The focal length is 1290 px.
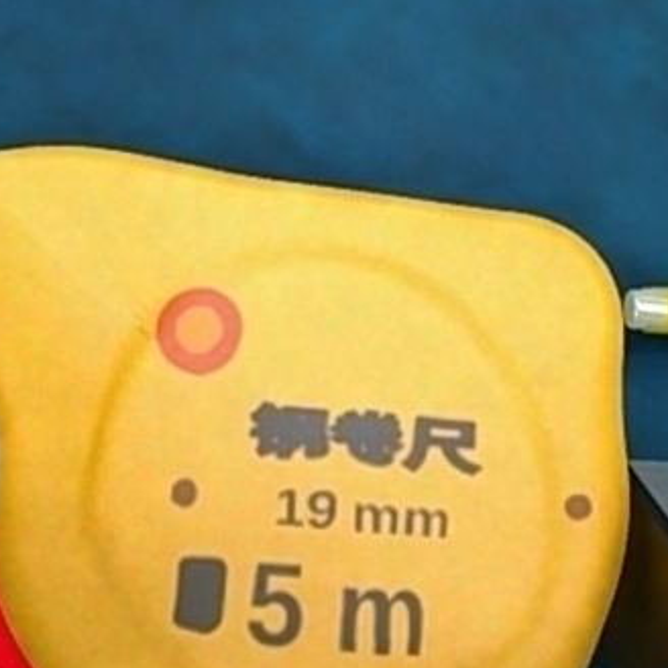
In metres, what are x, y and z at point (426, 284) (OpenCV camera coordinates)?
(0.010, -0.005, 0.137)

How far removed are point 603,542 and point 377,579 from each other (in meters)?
0.024

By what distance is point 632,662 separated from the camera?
138mm

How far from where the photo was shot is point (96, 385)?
0.440ft

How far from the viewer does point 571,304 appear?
138 millimetres

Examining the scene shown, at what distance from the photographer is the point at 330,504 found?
0.131 m

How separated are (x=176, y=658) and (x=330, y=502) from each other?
22mm

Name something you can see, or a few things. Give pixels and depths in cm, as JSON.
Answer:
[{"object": "yellow tape measure", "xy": [343, 561], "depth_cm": 13.0}]

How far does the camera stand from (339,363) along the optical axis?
134 mm

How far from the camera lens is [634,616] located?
0.138 meters

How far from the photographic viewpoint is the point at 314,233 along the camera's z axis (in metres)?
0.138

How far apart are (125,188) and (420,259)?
0.033 metres

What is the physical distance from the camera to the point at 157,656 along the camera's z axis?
128 millimetres

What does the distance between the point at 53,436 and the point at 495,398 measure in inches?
1.81

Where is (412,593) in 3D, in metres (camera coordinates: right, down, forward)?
(0.008, 0.026, 0.130)
